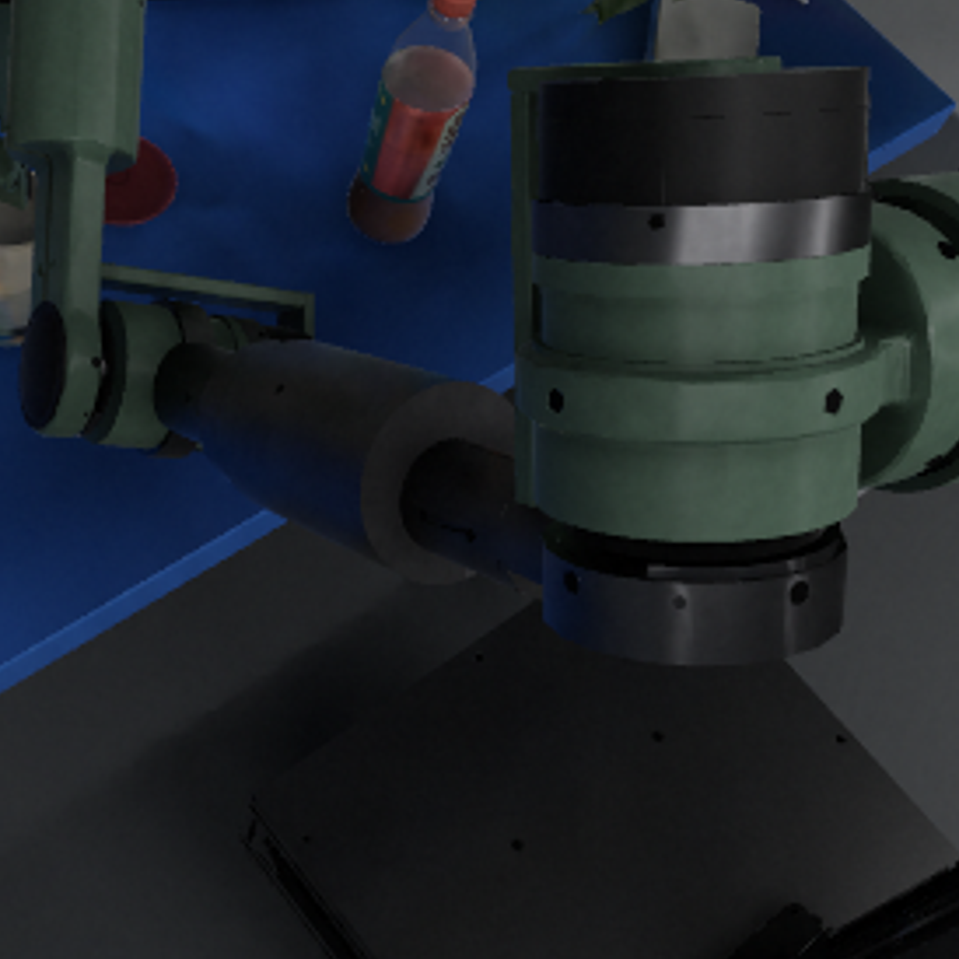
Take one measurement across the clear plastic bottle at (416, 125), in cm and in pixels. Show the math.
True span ≈ 6.2 cm
Endpoints: (371, 111), (454, 138)
Apparent span = √((454 - 371)² + (138 - 111)²) = 87 px
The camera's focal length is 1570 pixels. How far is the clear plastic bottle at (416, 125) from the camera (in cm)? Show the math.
Depth = focal length · true span / apparent span = 1570 · 6.2 / 87 = 111.9 cm
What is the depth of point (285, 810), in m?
1.41
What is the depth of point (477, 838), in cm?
143.1
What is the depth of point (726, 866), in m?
1.46
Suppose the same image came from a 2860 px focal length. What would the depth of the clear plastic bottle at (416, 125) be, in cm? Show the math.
Depth = focal length · true span / apparent span = 2860 · 6.2 / 87 = 203.8 cm
